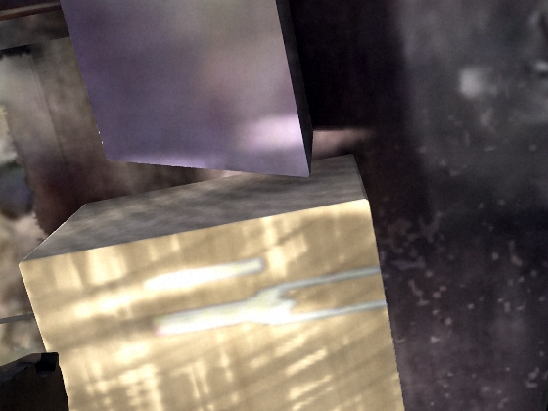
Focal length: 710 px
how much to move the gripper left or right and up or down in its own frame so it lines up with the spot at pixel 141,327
Move 34 millimetres to the left and 14 millimetres down.

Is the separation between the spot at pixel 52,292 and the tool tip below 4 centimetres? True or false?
False.

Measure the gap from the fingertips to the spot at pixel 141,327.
Looks like 51 millimetres.

